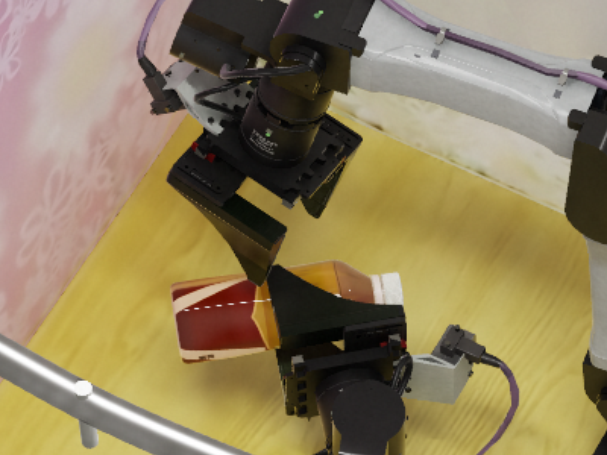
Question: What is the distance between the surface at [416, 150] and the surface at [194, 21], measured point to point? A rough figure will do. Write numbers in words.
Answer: fifty-one centimetres

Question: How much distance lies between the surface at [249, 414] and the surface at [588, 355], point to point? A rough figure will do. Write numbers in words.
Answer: thirty-two centimetres

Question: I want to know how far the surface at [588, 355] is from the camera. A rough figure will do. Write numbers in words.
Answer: three hundred centimetres

